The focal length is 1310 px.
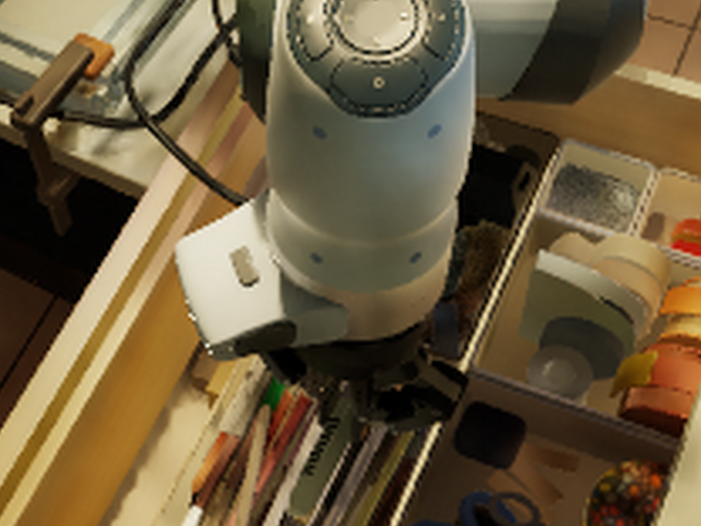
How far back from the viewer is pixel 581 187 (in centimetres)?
105.1

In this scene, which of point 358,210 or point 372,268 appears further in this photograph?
point 372,268

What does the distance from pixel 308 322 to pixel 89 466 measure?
1.088 ft

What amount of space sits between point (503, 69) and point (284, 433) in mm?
403

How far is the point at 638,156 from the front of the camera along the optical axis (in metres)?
1.047

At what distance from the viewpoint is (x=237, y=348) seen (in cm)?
61.4

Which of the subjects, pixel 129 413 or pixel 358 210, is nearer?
pixel 358 210

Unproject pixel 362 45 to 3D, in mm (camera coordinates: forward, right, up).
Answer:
(503, 4, 82)

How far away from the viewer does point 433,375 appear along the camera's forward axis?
2.337 feet

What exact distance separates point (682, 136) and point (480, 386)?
0.803ft

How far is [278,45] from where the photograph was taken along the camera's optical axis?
516 millimetres

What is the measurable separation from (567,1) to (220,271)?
197 millimetres

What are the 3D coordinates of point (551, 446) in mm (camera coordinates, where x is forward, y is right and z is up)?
(969, 146, -134)

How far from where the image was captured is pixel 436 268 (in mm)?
608

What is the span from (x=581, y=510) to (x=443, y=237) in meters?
0.410

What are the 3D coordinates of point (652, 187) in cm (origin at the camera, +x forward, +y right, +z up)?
(103.2, 22.9, 5.7)

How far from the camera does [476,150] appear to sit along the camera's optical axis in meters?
0.697

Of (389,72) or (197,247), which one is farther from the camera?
(197,247)

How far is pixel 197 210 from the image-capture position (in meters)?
0.922

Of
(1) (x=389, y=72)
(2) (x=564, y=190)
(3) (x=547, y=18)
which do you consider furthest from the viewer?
(2) (x=564, y=190)

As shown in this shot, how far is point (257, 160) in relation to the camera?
1.012 m

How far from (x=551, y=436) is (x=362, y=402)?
0.274 m

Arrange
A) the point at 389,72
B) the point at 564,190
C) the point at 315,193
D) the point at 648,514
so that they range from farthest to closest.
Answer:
the point at 564,190, the point at 648,514, the point at 315,193, the point at 389,72
